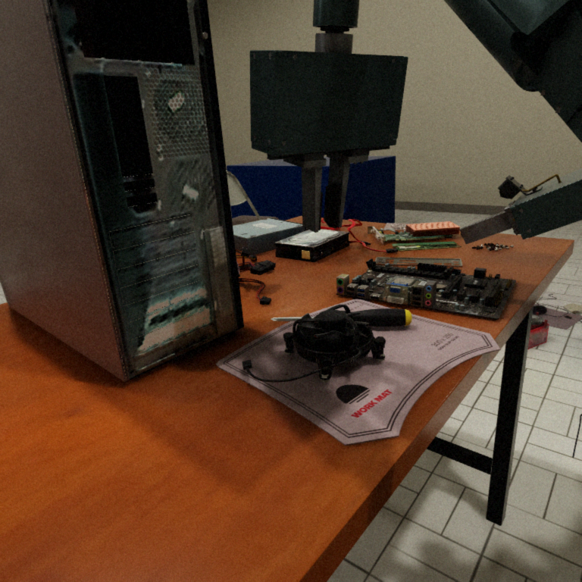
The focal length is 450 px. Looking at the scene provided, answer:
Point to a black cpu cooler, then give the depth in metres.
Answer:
(336, 334), 0.484 metres

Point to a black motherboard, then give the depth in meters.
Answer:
(493, 295), 0.632 meters

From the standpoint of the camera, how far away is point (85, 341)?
0.54 metres

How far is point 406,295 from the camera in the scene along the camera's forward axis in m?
0.65

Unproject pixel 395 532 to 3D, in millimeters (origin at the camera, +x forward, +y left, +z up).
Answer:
(1168, -275, -633)

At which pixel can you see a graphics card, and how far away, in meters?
(442, 227), 1.012 meters

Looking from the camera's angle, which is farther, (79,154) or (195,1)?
(195,1)

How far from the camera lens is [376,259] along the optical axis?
88.9 centimetres

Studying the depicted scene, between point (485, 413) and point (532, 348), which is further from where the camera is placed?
point (532, 348)

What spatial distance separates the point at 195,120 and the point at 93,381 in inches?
12.53

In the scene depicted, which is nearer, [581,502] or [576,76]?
[576,76]

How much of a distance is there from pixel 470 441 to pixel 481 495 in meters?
0.24

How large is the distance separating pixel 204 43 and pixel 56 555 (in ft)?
1.60

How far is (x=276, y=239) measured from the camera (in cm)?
101.9

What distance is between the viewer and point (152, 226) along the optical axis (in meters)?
0.48

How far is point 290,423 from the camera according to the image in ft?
1.37

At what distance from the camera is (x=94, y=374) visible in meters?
0.53

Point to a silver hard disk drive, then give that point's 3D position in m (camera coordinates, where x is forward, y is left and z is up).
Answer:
(300, 243), at (0.922, -0.020, 0.098)

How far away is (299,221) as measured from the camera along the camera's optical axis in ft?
4.32

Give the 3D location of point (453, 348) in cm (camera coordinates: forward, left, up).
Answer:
(52.9, -19.3, -6.8)

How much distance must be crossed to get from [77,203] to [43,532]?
11.26 inches
